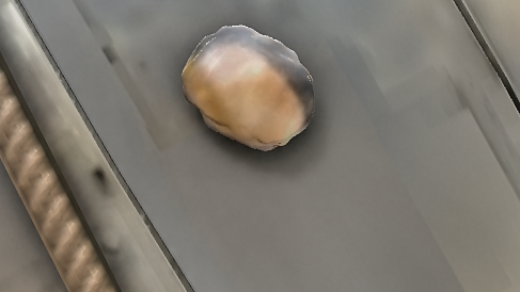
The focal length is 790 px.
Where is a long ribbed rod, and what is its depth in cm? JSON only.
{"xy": [24, 153], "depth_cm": 22.6}
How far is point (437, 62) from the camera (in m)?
0.263
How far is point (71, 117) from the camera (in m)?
0.241
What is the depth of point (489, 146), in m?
0.267
